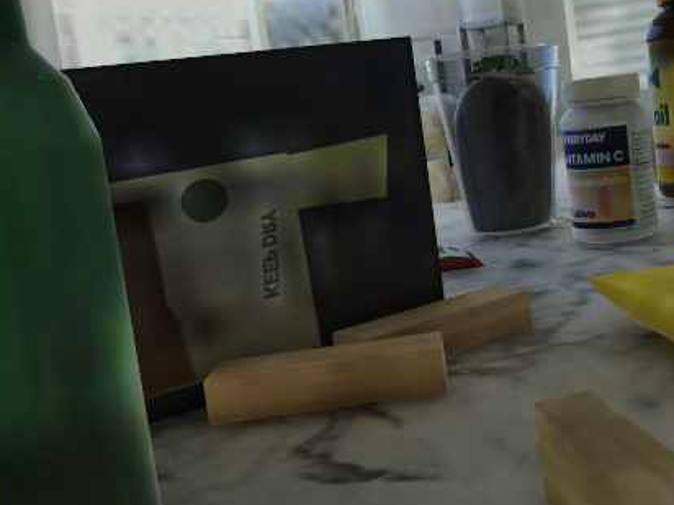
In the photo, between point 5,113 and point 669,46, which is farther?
point 669,46

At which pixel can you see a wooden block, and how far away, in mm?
(615,487), 166 mm

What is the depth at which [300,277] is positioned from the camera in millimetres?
355

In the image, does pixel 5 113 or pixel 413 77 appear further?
pixel 413 77

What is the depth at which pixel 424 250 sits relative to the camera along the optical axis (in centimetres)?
38.2

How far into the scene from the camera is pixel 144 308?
32.7 centimetres

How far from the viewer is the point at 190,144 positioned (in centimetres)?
33.1

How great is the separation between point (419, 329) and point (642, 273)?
85mm

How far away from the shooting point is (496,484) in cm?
23.3

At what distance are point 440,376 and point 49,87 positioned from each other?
15.2 centimetres

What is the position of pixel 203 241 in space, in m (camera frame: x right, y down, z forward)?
(-0.044, -0.004, 0.336)

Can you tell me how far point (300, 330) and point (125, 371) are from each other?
0.440 ft

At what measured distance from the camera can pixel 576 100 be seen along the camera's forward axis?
52.1 centimetres

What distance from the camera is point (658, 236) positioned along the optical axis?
1.730 ft

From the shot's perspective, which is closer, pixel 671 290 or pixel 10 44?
pixel 10 44

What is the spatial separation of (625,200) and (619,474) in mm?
374

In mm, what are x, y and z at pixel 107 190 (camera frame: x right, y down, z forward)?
(-50, -14, 227)

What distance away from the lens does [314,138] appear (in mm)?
354
